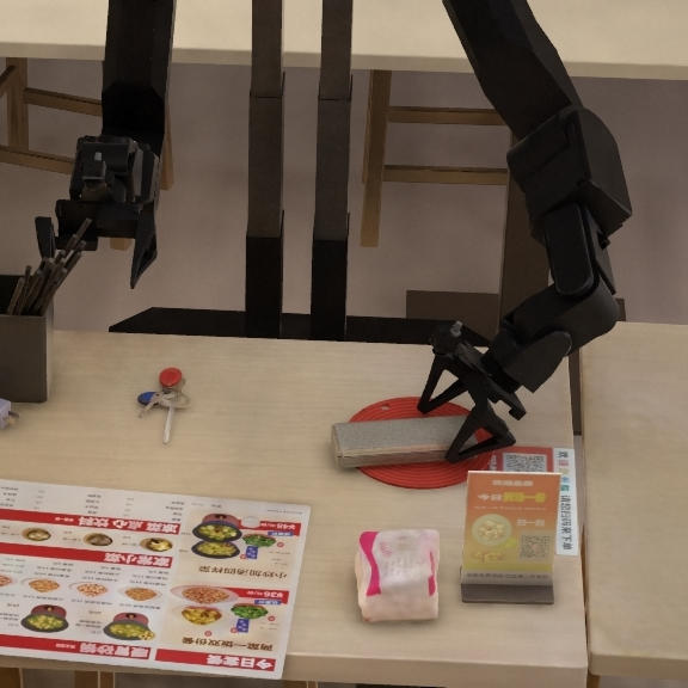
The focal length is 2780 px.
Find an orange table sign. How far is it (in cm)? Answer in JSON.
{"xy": [514, 527], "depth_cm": 299.7}
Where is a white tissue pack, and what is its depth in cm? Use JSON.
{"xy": [398, 560], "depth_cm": 298.7}
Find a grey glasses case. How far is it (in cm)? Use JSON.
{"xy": [349, 441], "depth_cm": 321.5}
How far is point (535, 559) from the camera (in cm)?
302.0
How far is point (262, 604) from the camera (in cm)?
301.6
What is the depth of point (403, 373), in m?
3.382
